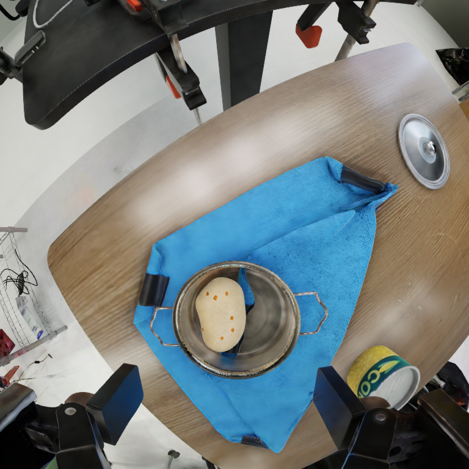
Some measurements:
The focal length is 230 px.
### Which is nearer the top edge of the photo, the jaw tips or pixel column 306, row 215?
Pixel column 306, row 215 is closer to the top edge than the jaw tips.

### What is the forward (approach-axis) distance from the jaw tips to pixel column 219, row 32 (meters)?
Looks like 0.148 meters.

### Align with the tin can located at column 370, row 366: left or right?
My answer: right.

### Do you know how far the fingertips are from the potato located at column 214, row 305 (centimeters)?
The gap is 6.3 centimeters.

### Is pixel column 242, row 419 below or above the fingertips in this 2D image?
In the 2D image, pixel column 242, row 419 is below the fingertips.

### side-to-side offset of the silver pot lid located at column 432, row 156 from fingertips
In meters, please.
I'd say 0.248 meters to the right.

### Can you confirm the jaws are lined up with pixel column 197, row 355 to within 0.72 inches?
No

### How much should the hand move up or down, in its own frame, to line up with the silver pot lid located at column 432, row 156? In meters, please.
You'd move 0.167 meters up.

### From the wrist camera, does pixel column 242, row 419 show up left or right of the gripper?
Should be right.

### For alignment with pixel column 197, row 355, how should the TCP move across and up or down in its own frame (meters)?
Shift 0.027 meters to the left and 0.030 meters down.

